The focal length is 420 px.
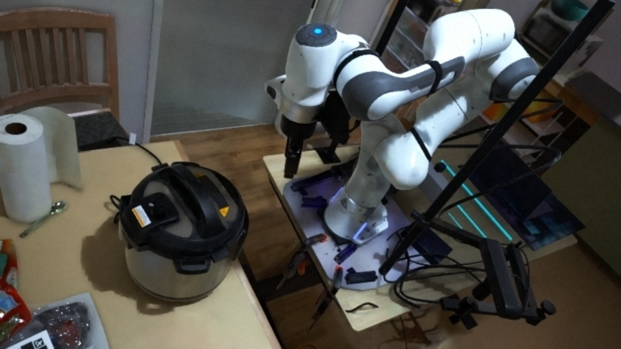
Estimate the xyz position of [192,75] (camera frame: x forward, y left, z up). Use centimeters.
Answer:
(264.2, 73.7, 61.7)

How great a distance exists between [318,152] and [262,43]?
3.856 feet

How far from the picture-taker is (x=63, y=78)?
1763 millimetres

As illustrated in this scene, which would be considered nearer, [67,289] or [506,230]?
[67,289]

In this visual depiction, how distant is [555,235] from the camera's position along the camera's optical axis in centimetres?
174.4

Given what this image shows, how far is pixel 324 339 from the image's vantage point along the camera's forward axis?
6.552 ft

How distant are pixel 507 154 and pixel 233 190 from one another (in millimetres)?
1156

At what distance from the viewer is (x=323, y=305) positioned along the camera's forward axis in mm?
1249

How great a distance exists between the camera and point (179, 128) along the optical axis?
265.1 centimetres

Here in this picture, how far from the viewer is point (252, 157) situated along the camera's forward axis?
2682 millimetres

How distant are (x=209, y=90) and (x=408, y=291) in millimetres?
1928

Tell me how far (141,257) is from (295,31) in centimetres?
183.8

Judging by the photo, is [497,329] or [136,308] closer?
[136,308]

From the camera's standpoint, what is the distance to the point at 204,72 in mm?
2630

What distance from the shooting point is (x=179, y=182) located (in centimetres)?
100.7

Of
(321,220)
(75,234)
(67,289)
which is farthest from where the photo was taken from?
(321,220)

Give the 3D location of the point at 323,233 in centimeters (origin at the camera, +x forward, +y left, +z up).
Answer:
(133.6, -4.2, -18.7)

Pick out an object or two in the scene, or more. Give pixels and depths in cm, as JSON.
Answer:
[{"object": "wooden chair", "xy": [91, 134], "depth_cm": 175.9}, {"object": "white paper towel roll", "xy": [44, 157], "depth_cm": 101.9}, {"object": "clear plastic bag", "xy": [69, 332], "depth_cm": 91.7}]
